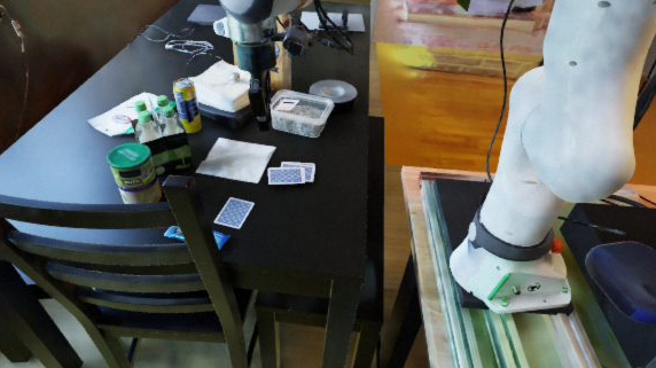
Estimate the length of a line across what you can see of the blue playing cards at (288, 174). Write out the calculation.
Actual size ~ 8.7 cm
Opposite edges: (268, 176), (302, 174)
Size in the image = sqrt((302 - 268)**2 + (176 - 174)**2) = 34 px
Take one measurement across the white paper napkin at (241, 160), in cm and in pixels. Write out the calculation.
Actual size ~ 16.4 cm
Opposite edges: (207, 155), (266, 165)
Size in the image = sqrt((266 - 207)**2 + (165 - 155)**2) = 60 px
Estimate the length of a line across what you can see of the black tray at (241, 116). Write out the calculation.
Actual size ~ 13.6 cm
Opposite edges: (203, 115), (248, 117)
Size in the image = sqrt((248 - 203)**2 + (117 - 115)**2) = 45 px
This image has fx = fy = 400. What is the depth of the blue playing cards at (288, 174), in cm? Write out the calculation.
Distance from the camera = focal length * actual size / size in the image = 400 * 8.7 / 34 = 102.4 cm
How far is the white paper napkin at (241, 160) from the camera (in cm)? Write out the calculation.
Distance from the camera = focal length * actual size / size in the image = 400 * 16.4 / 60 = 109.3 cm
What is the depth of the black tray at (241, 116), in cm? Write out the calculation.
Distance from the camera = focal length * actual size / size in the image = 400 * 13.6 / 45 = 120.9 cm
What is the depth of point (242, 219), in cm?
92.0
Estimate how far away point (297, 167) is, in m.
1.055
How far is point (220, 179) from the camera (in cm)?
102.1
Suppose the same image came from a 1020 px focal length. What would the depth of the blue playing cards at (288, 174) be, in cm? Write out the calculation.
Distance from the camera = focal length * actual size / size in the image = 1020 * 8.7 / 34 = 261.0 cm
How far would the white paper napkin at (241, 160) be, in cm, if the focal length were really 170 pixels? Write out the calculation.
Distance from the camera = focal length * actual size / size in the image = 170 * 16.4 / 60 = 46.5 cm
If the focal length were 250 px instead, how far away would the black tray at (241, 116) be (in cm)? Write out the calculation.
Distance from the camera = focal length * actual size / size in the image = 250 * 13.6 / 45 = 75.6 cm
